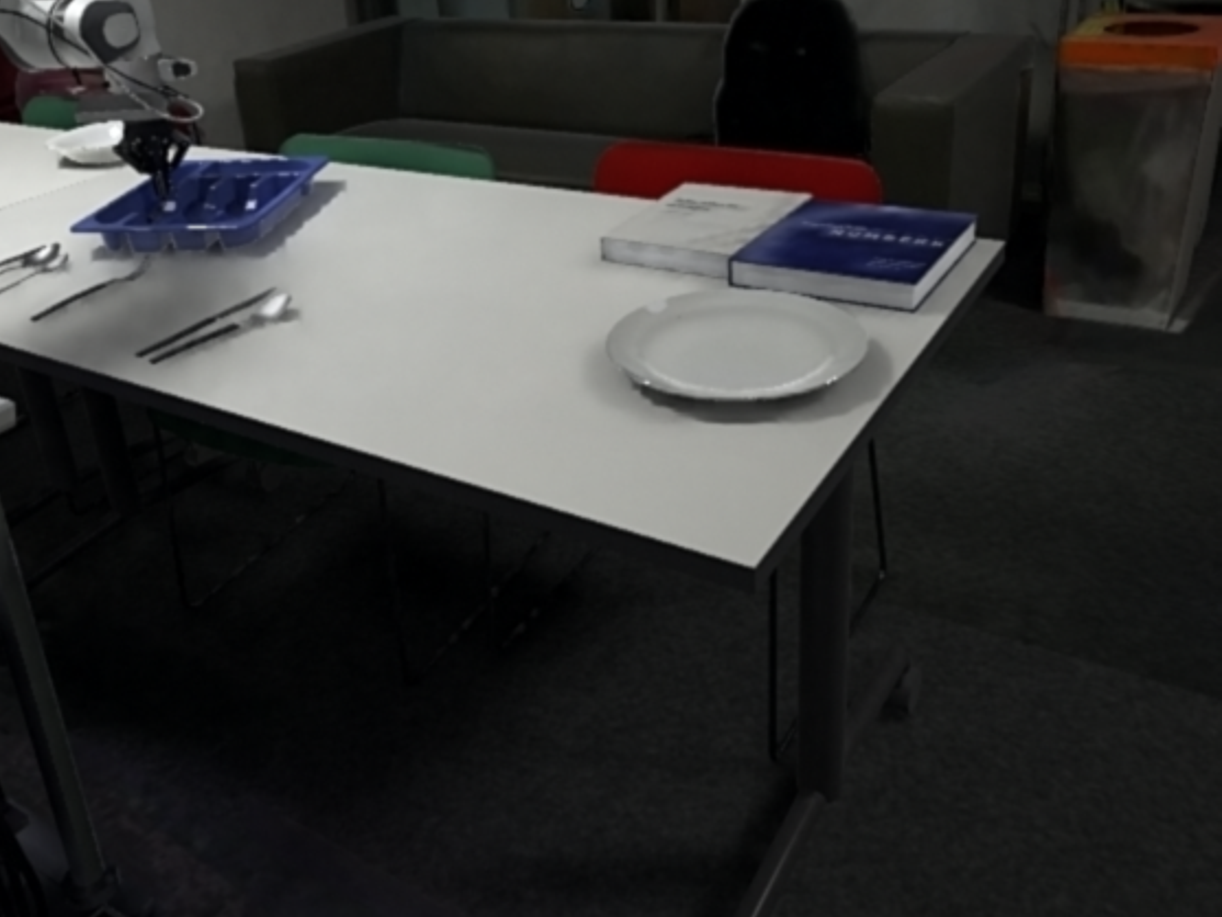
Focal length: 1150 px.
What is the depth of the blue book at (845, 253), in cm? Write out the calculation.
True size ~ 24.0 cm
Opposite edges: (748, 244), (956, 264)
Size in pixels = sqrt((956 - 748)**2 + (264 - 244)**2) = 209 px
Depth = focal length * true size / size in pixels = 1150 * 24.0 / 209 = 132.1 cm
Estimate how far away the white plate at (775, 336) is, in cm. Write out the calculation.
True size ~ 25.8 cm
Opposite edges: (606, 345), (868, 345)
Size in pixels = 868 - 606 = 262 px
Depth = focal length * true size / size in pixels = 1150 * 25.8 / 262 = 113.2 cm
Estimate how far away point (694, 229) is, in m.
1.439
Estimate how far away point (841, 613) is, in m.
1.288
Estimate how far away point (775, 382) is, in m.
1.103
